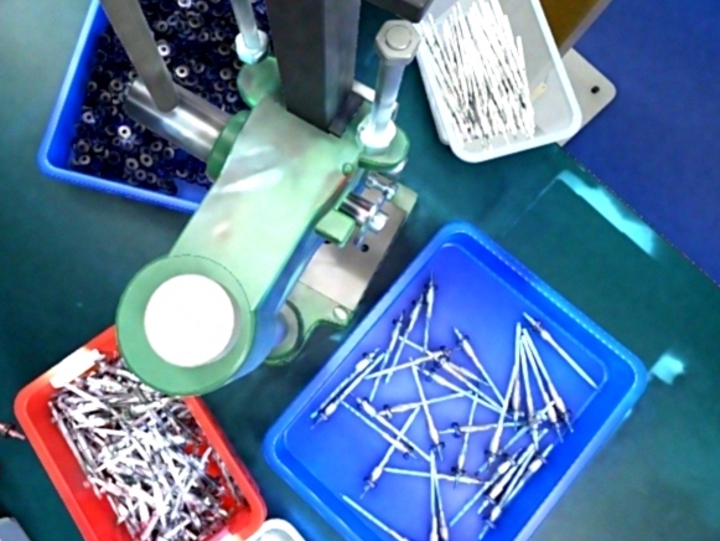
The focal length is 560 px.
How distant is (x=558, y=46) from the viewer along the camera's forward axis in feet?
3.284

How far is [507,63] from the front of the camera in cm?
58.7

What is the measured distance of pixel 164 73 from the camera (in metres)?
0.249

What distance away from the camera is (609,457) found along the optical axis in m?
0.588

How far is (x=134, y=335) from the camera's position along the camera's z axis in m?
0.227

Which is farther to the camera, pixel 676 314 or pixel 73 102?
pixel 676 314

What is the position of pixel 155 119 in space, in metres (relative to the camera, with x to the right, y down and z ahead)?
(-0.109, -0.080, 0.282)

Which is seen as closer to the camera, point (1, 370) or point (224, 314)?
point (224, 314)

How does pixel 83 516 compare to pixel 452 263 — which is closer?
pixel 83 516

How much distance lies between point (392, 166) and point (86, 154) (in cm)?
45.3

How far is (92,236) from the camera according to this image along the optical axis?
0.577 meters

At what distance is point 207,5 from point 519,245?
42.2 cm

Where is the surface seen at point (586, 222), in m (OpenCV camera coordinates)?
(0.231, -0.052, 0.612)

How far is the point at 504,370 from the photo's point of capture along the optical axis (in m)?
0.588

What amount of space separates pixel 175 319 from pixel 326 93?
10.3 centimetres

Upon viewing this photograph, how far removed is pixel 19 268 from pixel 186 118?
409 mm

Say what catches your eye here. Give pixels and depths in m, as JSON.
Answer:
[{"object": "blue tray", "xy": [352, 448], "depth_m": 0.570}, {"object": "green hand press", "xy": [276, 187], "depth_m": 0.237}]

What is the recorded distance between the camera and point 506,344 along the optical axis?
59.1cm
